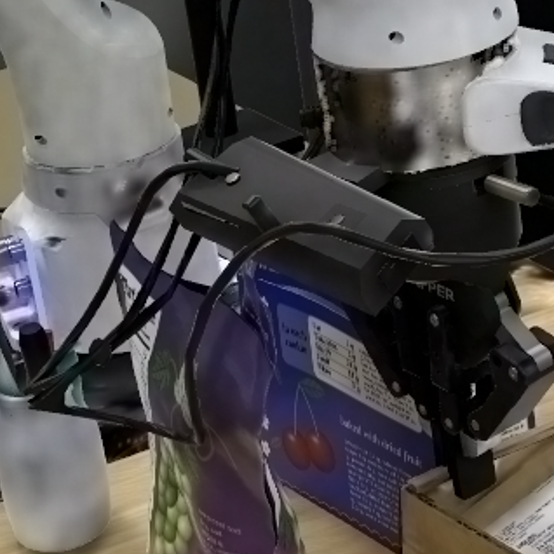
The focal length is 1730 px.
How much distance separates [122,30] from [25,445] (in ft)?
1.115

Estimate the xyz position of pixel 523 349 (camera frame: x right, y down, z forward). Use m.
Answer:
(0.105, 0.031, 0.744)

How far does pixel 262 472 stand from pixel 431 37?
0.212 metres

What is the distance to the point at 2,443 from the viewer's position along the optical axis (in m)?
0.991

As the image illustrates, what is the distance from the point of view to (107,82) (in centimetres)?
118.5

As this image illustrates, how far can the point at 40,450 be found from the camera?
98.0cm

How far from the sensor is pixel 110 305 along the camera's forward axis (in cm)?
124.7

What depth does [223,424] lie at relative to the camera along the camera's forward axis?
78.1 centimetres

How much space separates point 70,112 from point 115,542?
327 mm

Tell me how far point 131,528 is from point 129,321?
0.272 meters

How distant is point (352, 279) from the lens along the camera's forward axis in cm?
65.2

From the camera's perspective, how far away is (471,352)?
766 millimetres

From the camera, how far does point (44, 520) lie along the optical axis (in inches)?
39.16

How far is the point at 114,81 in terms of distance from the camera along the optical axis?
1.187 meters

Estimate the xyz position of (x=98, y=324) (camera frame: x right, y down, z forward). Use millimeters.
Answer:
(-129, 35, 1251)

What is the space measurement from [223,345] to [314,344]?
18.8cm

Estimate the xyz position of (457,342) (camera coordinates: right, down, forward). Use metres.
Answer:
(0.080, 0.029, 0.770)

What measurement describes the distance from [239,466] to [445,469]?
101mm
